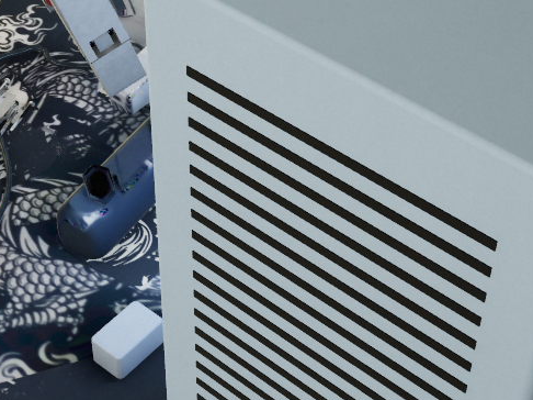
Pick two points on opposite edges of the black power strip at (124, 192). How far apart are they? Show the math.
Physical span ≈ 5.4 cm
Edges: (94, 164), (145, 213)
Apparent span = √((145 − 94)² + (213 − 164)²) = 71 px
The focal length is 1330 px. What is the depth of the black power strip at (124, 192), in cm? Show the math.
Distance from the camera = focal length × physical span / apparent span = 1330 × 5.4 / 71 = 101.2 cm
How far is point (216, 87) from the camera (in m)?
0.527
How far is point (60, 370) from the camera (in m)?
0.909
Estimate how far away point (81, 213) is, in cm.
95.9
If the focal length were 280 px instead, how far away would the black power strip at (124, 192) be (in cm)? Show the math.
Distance from the camera = focal length × physical span / apparent span = 280 × 5.4 / 71 = 21.3 cm
